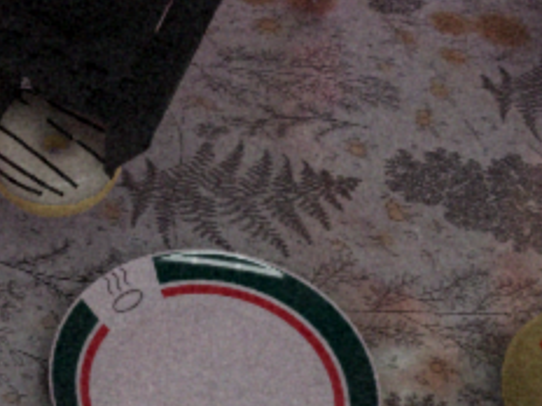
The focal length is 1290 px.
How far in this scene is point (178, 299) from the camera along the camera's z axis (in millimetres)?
752

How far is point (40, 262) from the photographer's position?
0.76m

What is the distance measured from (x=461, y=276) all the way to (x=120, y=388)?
233mm

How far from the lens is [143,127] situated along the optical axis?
57.6 centimetres

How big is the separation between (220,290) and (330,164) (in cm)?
14.4

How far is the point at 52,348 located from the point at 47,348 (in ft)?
0.08

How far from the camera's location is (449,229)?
2.748 feet

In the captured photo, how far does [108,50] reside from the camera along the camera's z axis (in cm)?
56.7

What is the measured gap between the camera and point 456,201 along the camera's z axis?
85.6cm

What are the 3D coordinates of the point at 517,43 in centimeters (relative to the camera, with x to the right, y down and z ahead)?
(18.5, -12.1, 98.5)

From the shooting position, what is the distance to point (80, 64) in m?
0.56

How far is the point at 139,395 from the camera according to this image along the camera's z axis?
0.70m

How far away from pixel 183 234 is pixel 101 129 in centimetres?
16.6

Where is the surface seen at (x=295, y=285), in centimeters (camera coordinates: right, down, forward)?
(1.4, 4.8, 76.0)
